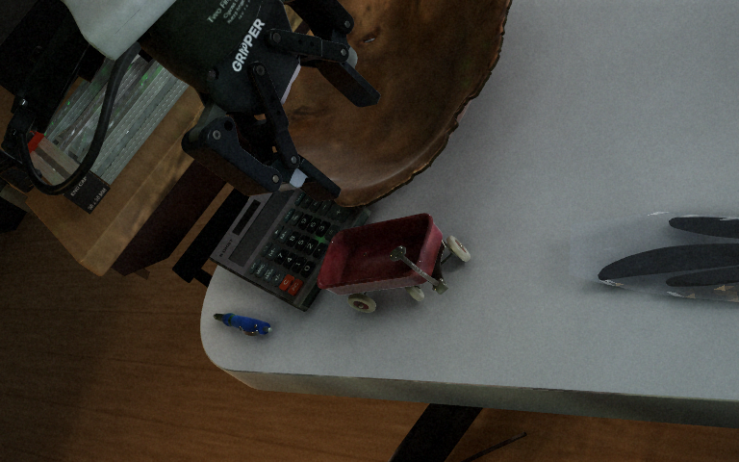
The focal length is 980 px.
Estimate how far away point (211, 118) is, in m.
0.565
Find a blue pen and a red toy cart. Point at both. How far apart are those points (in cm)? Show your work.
Blue pen: pixel (254, 328), depth ≈ 79.7 cm
Red toy cart: pixel (416, 238), depth ≈ 69.7 cm
Gap across the image ≈ 14.6 cm
Depth gap = 79.7 - 69.7 = 10.0 cm
Straight-line distance = sqrt(gap across the image^2 + depth gap^2) = sqrt(14.6^2 + 10.0^2) = 17.7 cm
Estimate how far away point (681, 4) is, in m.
0.687
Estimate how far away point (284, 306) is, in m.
0.804
